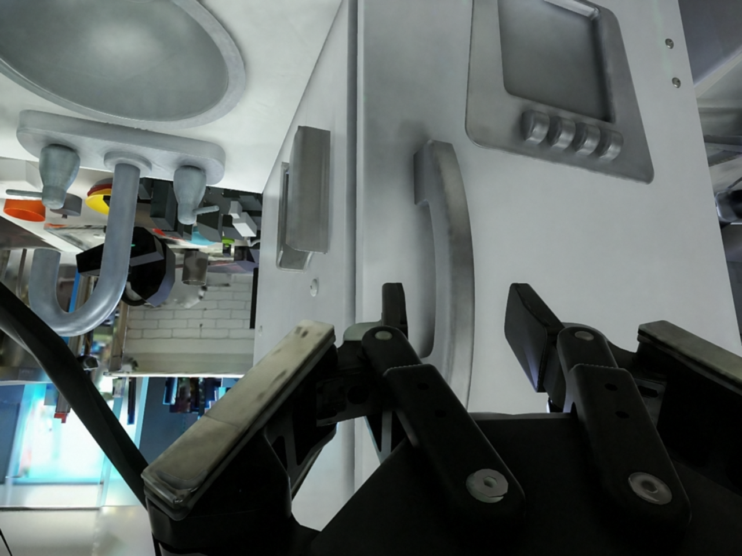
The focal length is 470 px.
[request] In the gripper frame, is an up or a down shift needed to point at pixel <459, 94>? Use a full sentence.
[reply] To aim directly at pixel <459, 94>, the end effector must shift, in its own frame, up.
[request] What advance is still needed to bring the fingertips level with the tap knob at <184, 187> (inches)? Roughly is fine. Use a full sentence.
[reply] The tap knob at <184, 187> lies ahead of the gripper tips, along the gripper axis, by 10 in.
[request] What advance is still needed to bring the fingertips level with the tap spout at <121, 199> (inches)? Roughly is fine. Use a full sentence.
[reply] The tap spout at <121, 199> lies ahead of the gripper tips, along the gripper axis, by 9 in.
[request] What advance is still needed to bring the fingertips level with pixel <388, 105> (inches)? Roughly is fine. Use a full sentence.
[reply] Pixel <388, 105> lies ahead of the gripper tips, along the gripper axis, by 3 in.
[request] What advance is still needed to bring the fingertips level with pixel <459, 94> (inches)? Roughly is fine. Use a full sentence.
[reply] Pixel <459, 94> lies ahead of the gripper tips, along the gripper axis, by 4 in.
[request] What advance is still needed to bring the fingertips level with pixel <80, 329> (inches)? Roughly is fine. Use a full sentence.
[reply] Pixel <80, 329> lies ahead of the gripper tips, along the gripper axis, by 7 in.
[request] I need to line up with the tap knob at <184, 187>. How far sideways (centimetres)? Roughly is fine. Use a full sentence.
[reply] The lateral move that lines the hand up with the tap knob at <184, 187> is 19 cm to the left.
